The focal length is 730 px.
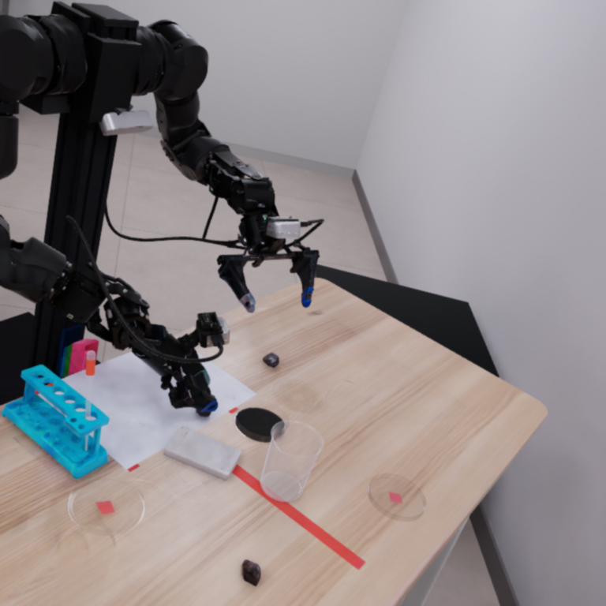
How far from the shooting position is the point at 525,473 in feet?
6.66

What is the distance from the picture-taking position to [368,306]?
1.66m

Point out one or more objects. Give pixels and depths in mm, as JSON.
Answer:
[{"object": "clear plastic beaker", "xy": [284, 448], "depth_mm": 1088}, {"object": "dark mineral", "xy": [255, 574], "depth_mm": 911}, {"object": "dropper", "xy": [91, 362], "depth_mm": 953}, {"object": "clear petri dish", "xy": [106, 497], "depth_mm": 971}, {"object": "light grey rectangular block", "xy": [197, 444], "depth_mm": 1091}, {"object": "blue test tube rack", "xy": [68, 436], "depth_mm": 1027}]

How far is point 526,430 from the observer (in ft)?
4.56

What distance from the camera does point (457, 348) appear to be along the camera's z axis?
2.23m

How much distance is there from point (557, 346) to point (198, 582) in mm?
1394

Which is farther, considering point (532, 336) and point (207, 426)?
point (532, 336)

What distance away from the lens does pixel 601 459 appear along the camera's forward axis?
1715 millimetres

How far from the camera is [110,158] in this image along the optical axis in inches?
42.95

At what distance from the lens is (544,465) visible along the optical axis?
6.389ft

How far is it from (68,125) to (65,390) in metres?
0.38

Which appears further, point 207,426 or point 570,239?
point 570,239

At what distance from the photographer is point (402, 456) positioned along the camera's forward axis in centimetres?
122.0

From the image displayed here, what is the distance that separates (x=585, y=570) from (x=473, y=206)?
146.1 centimetres

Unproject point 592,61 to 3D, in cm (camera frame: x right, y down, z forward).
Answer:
(83.6, -69.7, 212.3)

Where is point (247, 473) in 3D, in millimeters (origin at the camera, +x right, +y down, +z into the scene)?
(-82, 251, 1086)

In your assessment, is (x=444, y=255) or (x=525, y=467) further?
(x=444, y=255)

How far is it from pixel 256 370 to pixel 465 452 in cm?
39.5
